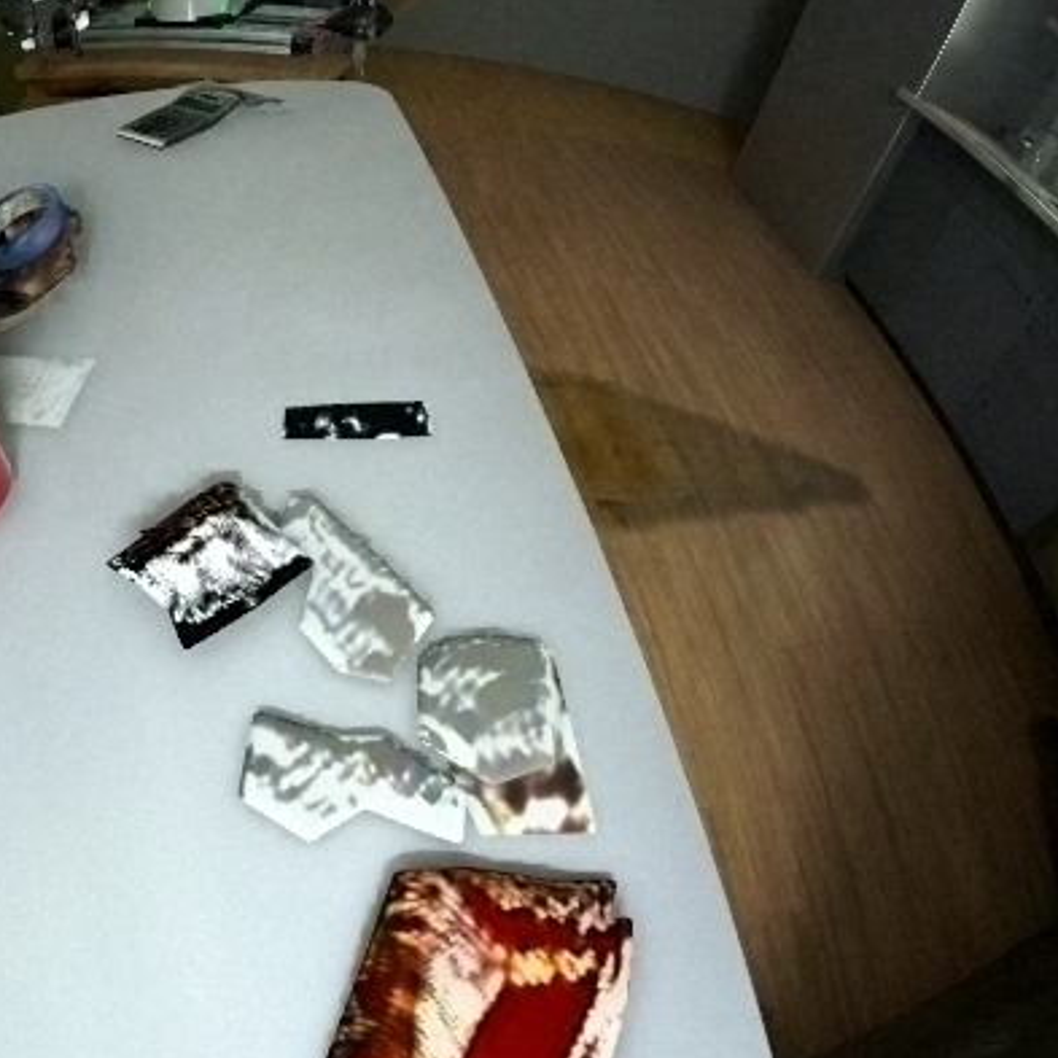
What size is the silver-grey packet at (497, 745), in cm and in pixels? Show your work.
Real span ≈ 12.4 cm
Opposite edges: (470, 635), (520, 834)
Span in the image = √((520 - 470)² + (834 - 635)²) = 205 px
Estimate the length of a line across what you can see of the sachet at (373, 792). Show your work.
Real span ≈ 12.6 cm
Opposite edges: (242, 767), (465, 810)
Span in the image = √((465 - 242)² + (810 - 767)²) = 227 px
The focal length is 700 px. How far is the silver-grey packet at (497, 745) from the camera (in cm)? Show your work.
Depth = focal length · real span / span in the image = 700 · 12.4 / 205 = 42.3 cm
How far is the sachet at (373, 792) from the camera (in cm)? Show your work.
Depth = focal length · real span / span in the image = 700 · 12.6 / 227 = 38.9 cm
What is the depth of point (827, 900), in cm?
111.0
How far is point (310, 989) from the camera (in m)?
0.32
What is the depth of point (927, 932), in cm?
109.5
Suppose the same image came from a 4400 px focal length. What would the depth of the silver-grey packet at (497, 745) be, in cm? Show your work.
Depth = focal length · real span / span in the image = 4400 · 12.4 / 205 = 266.1 cm
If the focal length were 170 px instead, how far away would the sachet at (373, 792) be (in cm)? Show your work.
Depth = focal length · real span / span in the image = 170 · 12.6 / 227 = 9.4 cm
